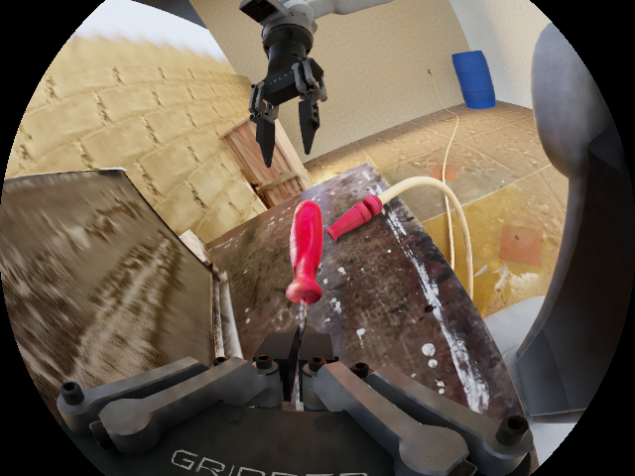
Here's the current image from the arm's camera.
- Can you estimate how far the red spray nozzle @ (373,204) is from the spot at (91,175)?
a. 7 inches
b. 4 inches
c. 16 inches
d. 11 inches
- c
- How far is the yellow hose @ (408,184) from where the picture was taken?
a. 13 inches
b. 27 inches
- a
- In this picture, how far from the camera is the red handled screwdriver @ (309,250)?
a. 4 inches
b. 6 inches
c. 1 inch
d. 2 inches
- b
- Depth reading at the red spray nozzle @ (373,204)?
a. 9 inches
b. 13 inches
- b
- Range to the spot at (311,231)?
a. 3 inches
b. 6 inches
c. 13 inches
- b
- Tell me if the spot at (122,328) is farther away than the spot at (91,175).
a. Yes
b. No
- b
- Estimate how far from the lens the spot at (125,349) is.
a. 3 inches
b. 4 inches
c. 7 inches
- b
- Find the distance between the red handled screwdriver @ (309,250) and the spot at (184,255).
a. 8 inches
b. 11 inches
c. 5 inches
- b
